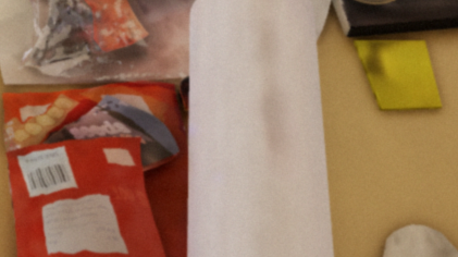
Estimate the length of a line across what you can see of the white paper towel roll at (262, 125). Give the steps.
True span ≈ 10.3 cm
Edges: (189, 125), (323, 125)
Apparent span = 323 - 189 = 134 px
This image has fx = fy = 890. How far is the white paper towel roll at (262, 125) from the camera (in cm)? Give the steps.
Distance = focal length · true span / apparent span = 890 · 10.3 / 134 = 68.4 cm
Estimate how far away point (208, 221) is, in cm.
64.5
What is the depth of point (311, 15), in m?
0.751
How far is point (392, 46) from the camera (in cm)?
83.4
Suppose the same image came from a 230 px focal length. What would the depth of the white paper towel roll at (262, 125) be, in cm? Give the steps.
Distance = focal length · true span / apparent span = 230 · 10.3 / 134 = 17.7 cm
